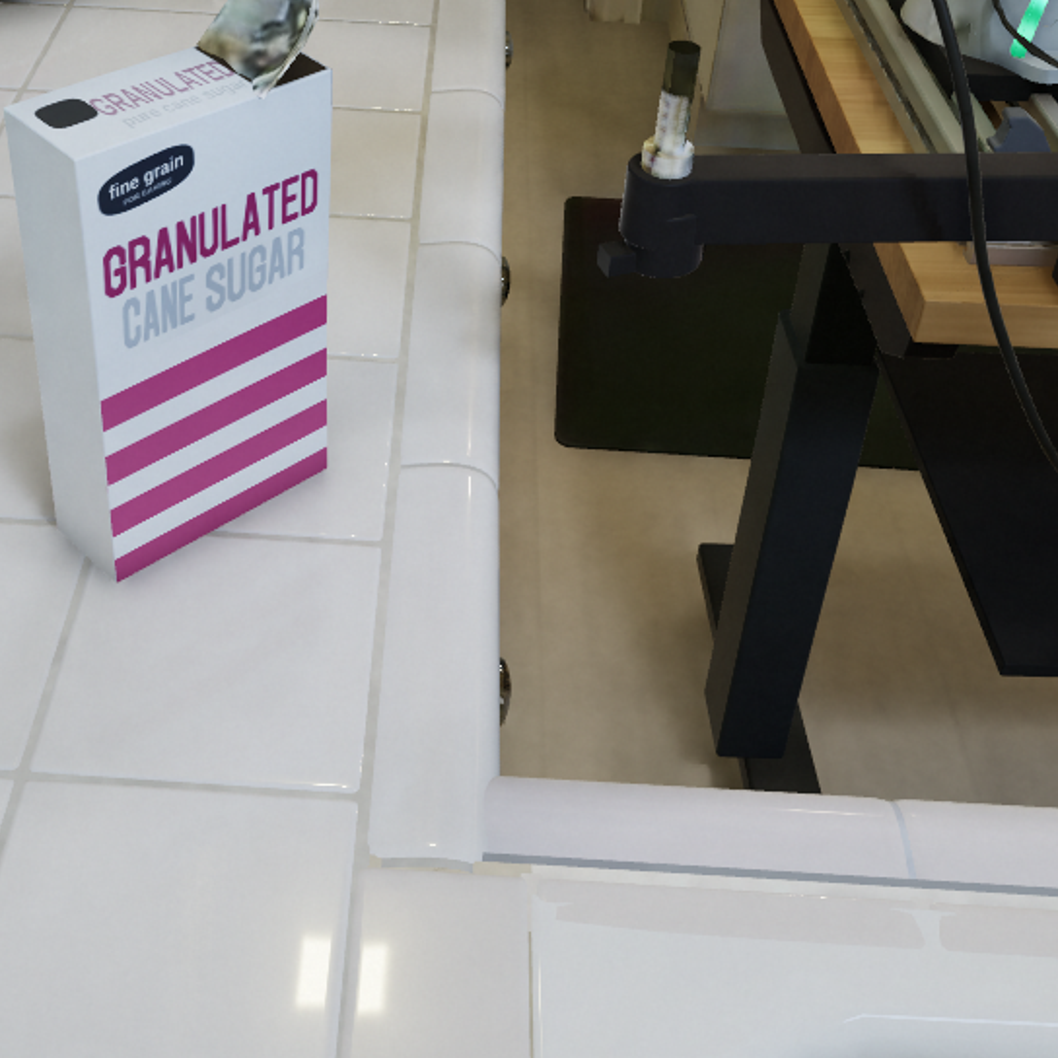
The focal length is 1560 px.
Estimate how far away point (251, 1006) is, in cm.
41.2
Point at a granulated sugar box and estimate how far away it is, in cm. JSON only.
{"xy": [113, 176], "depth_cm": 44.7}
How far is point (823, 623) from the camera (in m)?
1.837
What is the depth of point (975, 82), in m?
1.051
